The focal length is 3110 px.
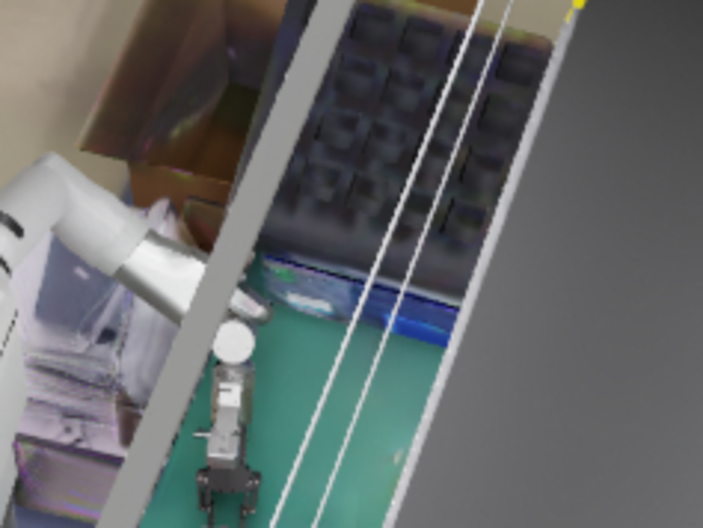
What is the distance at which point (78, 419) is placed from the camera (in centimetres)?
482.0

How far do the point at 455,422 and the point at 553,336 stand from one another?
176 millimetres

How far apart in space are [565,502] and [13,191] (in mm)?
828

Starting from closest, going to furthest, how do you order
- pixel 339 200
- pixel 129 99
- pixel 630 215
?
pixel 630 215, pixel 339 200, pixel 129 99

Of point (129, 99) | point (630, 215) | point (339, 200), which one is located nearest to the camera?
point (630, 215)

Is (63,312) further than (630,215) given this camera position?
Yes

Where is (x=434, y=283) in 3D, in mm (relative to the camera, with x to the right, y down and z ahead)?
(116, 27, 4344)

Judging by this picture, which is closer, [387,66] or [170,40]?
[387,66]

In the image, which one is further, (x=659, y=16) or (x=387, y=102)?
(x=387, y=102)

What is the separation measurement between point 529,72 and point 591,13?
0.35 m

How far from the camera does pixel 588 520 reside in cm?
380.5

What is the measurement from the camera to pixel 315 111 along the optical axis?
4.48 metres

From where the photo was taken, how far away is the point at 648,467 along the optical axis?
3843 millimetres

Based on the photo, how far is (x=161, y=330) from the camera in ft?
15.31

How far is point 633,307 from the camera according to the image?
3.96m

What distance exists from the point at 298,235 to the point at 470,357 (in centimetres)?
53.0

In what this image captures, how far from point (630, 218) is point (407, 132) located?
54.6 cm

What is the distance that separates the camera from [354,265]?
437.1 centimetres

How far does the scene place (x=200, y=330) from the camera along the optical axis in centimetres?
342.6

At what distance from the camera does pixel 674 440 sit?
3.86 m

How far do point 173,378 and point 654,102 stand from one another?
1000 mm

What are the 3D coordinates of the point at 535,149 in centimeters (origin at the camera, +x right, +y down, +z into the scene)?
(24.1, -15.0, 408.6)

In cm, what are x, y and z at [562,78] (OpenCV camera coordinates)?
(28.0, -24.7, 414.5)
